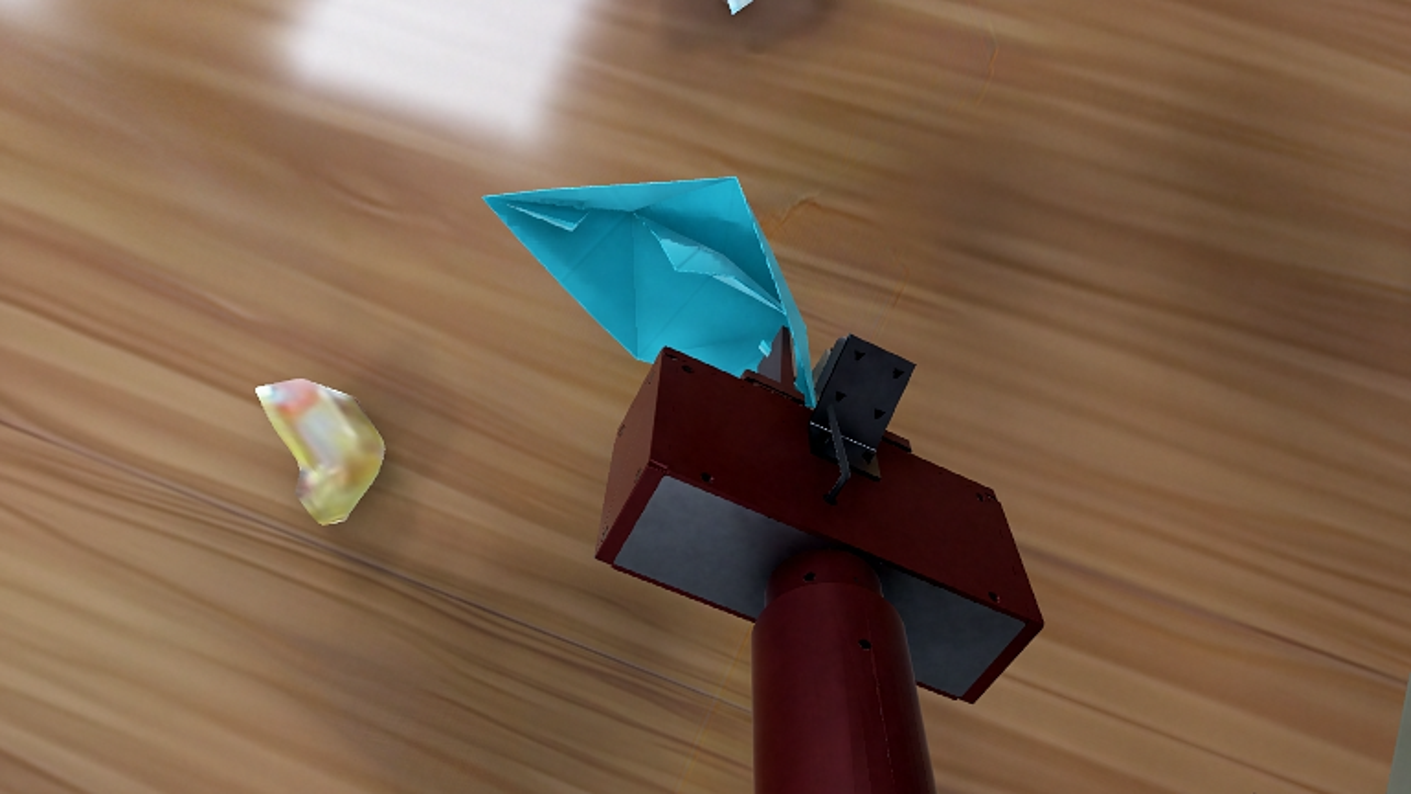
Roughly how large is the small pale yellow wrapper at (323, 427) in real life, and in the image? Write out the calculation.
Physical size ≈ 7.1 cm
Edges: (306, 380), (353, 507)
Size in pixels = √((353 - 306)² + (507 - 380)²) = 135 px
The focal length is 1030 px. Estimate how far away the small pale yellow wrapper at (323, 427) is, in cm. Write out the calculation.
Depth = focal length · physical size / size in pixels = 1030 · 7.1 / 135 = 54.2 cm
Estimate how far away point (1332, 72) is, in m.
0.587
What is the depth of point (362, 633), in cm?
54.0
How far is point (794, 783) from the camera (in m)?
0.245
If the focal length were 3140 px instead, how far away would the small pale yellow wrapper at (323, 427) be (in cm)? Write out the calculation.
Depth = focal length · physical size / size in pixels = 3140 · 7.1 / 135 = 165.1 cm
